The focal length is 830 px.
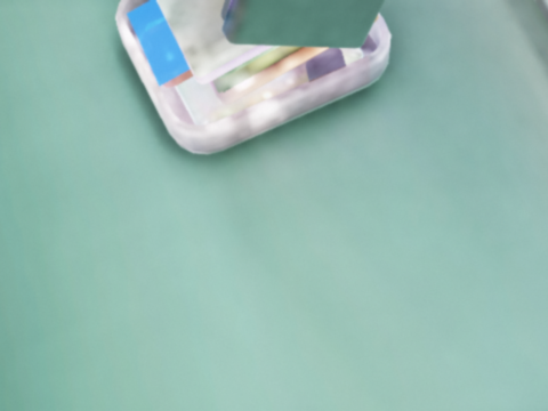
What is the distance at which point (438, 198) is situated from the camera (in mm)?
148

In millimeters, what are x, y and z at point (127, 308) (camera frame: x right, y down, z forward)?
(-25, 18, 142)

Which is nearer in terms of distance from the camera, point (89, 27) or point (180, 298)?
point (180, 298)

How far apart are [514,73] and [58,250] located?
0.302 feet

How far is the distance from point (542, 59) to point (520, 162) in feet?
0.080

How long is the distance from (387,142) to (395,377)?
0.045 meters

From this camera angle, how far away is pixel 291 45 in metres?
0.136

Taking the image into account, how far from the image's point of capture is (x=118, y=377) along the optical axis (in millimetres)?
136

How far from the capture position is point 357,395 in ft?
0.433

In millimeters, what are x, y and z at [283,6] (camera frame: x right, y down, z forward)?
(2, -31, 129)

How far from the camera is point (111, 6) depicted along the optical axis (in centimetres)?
17.6

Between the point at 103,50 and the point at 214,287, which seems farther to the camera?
the point at 103,50

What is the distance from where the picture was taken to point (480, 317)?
137 mm

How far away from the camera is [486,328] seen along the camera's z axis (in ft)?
0.446

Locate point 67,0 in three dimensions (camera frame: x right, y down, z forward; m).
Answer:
(-0.044, -0.044, 0.177)

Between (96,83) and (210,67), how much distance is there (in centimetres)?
3.3

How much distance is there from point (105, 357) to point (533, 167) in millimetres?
82

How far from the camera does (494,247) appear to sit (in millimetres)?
143

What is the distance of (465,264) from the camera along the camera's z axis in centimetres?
14.2

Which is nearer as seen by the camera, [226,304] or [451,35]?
[226,304]

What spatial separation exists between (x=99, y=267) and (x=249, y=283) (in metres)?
0.027
